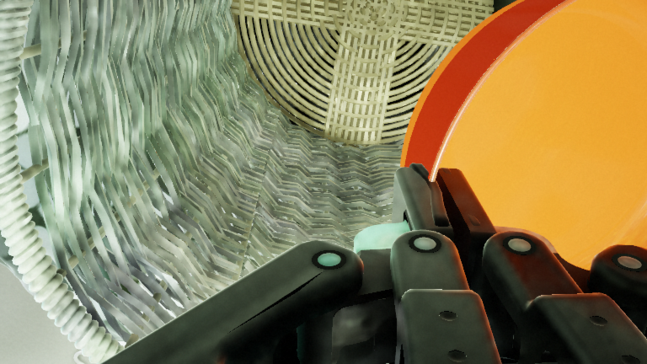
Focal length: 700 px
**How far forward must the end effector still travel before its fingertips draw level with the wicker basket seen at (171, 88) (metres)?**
0.164

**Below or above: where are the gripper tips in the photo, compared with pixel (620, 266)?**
above

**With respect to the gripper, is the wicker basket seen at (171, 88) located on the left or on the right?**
left

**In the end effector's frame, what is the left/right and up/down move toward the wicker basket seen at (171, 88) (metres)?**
0.088 to the left, 0.018 down

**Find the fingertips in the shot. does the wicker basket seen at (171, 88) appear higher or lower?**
higher

